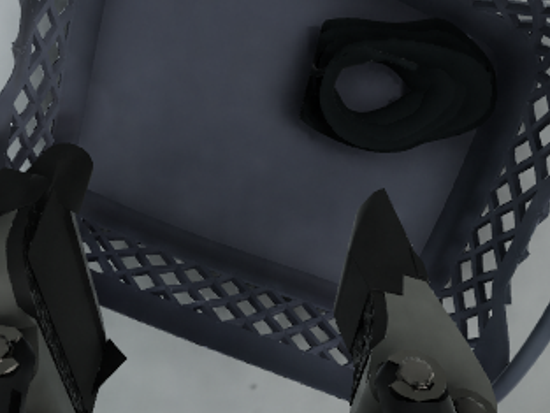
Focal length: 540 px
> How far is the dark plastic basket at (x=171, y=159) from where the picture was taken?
About 236 mm from the camera.
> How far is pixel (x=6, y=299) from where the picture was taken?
About 78 mm from the camera.
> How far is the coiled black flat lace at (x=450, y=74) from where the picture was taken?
About 222 mm from the camera.
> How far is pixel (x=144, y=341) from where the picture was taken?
About 260 mm from the camera.
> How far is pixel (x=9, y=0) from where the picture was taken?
About 218 mm from the camera.
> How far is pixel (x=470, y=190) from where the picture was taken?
About 236 mm from the camera.
